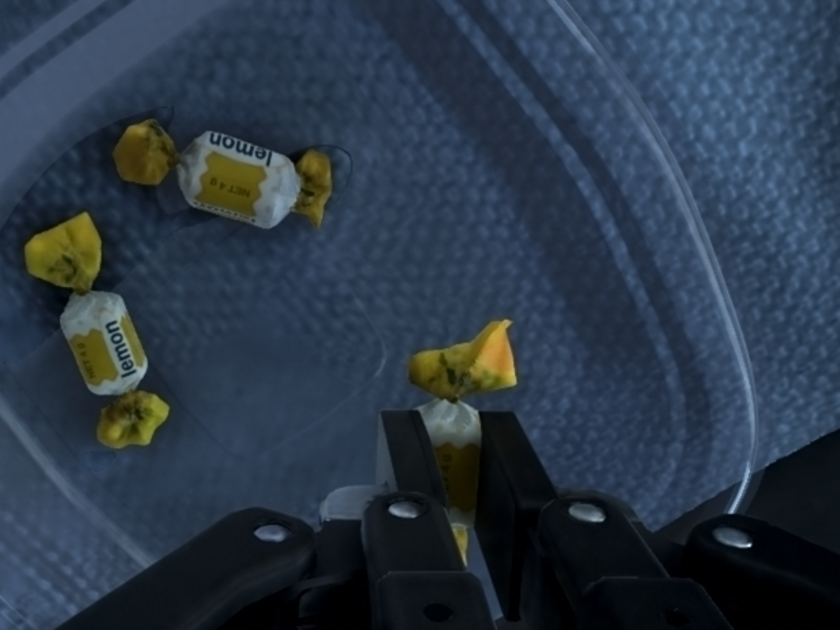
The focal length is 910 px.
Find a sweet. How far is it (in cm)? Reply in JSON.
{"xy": [245, 179], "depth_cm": 19.6}
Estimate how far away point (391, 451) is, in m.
0.150
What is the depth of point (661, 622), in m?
0.096
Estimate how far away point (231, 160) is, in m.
0.196
